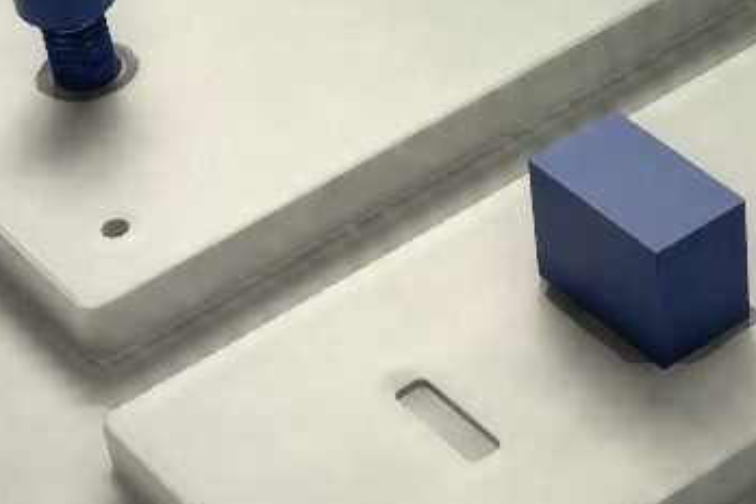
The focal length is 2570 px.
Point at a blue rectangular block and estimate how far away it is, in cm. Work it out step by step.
Pixel: (678, 268)
Edges: (534, 155), (748, 319)
Size in pixels = √((748 - 534)² + (319 - 155)²) = 270 px
Real size ≈ 2.9 cm
Distance from the camera = focal length × real size / size in pixels = 2570 × 2.9 / 270 = 27.6 cm
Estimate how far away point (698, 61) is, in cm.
32.2
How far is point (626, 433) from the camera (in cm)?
26.4
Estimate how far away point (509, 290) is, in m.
0.282
